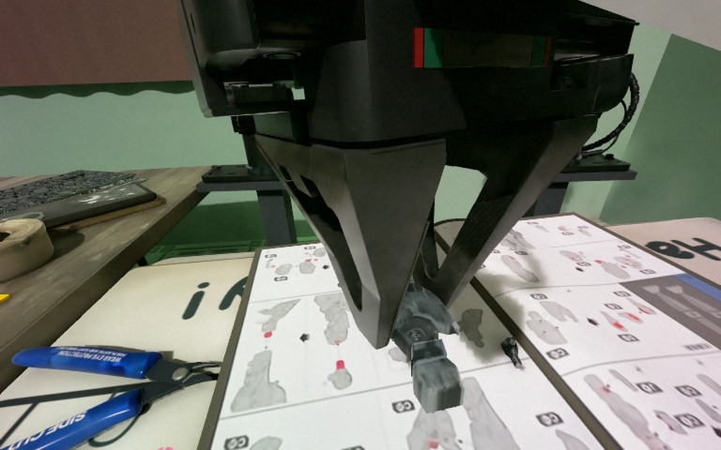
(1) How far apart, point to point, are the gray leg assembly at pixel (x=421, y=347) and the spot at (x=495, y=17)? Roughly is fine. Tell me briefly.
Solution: Roughly 8 cm.
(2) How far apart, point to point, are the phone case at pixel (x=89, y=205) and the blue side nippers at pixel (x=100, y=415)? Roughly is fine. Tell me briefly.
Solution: Roughly 33 cm.
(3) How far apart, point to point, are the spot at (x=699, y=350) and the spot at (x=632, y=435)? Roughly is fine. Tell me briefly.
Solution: Roughly 9 cm.
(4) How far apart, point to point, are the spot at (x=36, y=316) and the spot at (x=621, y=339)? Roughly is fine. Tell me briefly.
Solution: Roughly 40 cm.
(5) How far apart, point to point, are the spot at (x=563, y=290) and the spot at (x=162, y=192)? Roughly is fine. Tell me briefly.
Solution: Roughly 53 cm.
